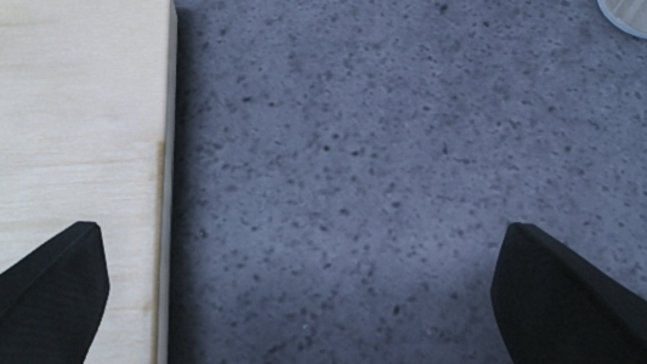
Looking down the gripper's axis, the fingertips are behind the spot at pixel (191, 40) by 12.5 cm.
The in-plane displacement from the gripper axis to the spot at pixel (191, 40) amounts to 4.8 cm left and 1.5 cm up.
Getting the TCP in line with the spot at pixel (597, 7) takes 12.7 cm right and 2.3 cm up.
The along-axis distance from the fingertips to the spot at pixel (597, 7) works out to 14.7 cm.
